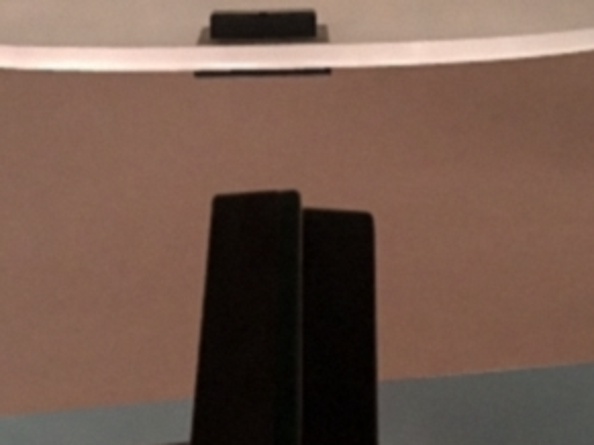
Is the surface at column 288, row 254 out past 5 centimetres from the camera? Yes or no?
Yes
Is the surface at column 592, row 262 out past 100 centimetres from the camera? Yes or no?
No
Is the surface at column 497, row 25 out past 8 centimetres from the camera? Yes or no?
Yes
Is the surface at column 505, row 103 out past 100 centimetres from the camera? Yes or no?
No
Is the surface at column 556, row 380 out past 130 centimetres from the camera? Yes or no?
Yes
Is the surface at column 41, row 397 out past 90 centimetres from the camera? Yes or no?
No
